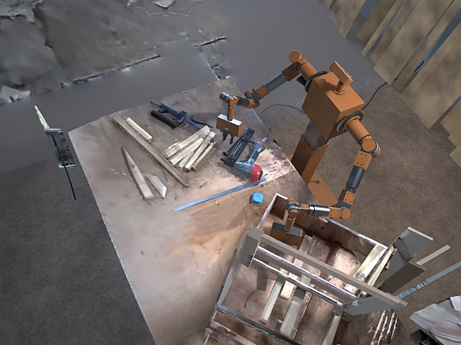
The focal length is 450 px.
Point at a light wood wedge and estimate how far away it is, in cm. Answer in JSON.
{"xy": [133, 170], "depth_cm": 272.6}
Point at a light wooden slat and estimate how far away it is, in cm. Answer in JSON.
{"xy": [306, 242], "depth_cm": 260.6}
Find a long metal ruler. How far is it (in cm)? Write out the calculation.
Position in the image: (199, 200)
Opposite edges: (173, 210), (265, 178)
Apparent size = √((265 - 173)² + (210 - 178)²) = 97 px
Physical size ≈ 61.1 cm
Depth = focal length × physical size / apparent size = 450 × 61.1 / 97 = 283.5 cm
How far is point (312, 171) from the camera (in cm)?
314.5
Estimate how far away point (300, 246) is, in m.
2.600
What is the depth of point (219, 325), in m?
2.294
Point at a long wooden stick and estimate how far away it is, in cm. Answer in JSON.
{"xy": [154, 152], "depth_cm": 281.7}
